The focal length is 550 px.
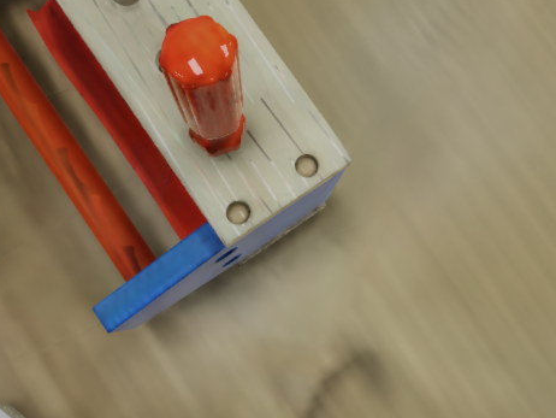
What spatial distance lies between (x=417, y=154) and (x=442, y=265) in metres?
0.078

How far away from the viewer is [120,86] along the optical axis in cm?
25.1

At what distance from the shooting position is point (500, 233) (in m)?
0.365

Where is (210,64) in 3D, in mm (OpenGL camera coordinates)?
(-21, 44, -170)

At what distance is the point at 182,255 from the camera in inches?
9.97

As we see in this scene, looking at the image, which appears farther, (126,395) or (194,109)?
(126,395)

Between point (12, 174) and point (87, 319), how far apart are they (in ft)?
0.348

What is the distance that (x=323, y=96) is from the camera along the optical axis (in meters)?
0.379

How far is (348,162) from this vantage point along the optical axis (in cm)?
24.8

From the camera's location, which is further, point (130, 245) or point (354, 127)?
point (354, 127)

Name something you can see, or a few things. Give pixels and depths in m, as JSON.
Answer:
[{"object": "red toy screwdriver handle", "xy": [211, 78], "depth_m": 0.170}]

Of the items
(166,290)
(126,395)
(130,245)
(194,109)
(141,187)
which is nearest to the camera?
(194,109)

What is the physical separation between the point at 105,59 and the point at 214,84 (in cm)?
10.3

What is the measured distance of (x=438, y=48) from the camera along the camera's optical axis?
388mm

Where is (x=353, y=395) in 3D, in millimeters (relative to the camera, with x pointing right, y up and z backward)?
(48, -119, -345)

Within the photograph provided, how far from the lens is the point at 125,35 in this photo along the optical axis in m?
0.255

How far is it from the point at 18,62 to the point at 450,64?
277 mm

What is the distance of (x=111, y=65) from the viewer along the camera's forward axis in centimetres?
25.3
